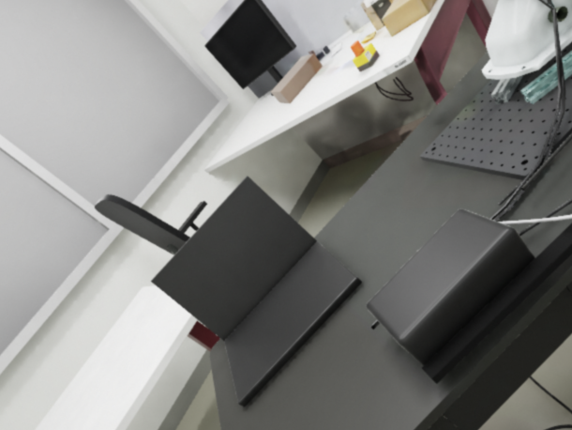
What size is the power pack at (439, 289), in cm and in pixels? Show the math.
True span ≈ 19.7 cm
Opposite edges: (392, 337), (505, 224)
Span in the image = √((505 − 392)² + (337 − 224)²) = 160 px
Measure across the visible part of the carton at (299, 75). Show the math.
True span ≈ 30.5 cm
Opposite edges: (278, 100), (315, 57)
Span in the image = √((315 − 278)² + (100 − 57)²) = 57 px
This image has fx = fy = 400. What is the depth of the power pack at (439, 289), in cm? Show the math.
Depth = focal length × true span / span in the image = 400 × 19.7 / 160 = 49.2 cm
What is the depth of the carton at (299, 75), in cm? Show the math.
Depth = focal length × true span / span in the image = 400 × 30.5 / 57 = 214.0 cm
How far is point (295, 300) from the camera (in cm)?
87.6
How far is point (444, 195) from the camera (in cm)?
77.2
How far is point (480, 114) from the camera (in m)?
0.840
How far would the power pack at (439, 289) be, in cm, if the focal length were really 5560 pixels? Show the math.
Depth = focal length × true span / span in the image = 5560 × 19.7 / 160 = 684.6 cm
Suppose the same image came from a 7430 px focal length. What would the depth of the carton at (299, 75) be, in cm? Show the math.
Depth = focal length × true span / span in the image = 7430 × 30.5 / 57 = 3975.7 cm
